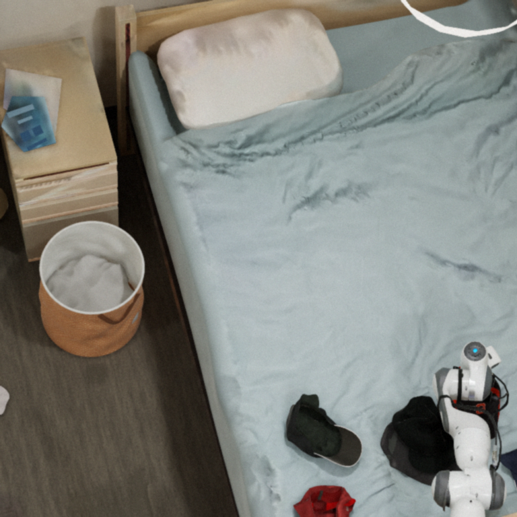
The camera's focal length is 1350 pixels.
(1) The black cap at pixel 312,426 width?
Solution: Just about 0.14 meters.
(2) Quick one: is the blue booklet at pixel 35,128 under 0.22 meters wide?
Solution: yes
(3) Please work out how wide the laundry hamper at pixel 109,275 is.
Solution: Close to 0.38 meters.
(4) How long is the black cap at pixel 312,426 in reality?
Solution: Somewhere around 0.28 meters.
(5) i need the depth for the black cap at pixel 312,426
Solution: Depth: 4.48 meters.
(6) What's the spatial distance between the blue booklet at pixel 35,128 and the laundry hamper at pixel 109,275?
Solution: Roughly 0.68 meters in a straight line.
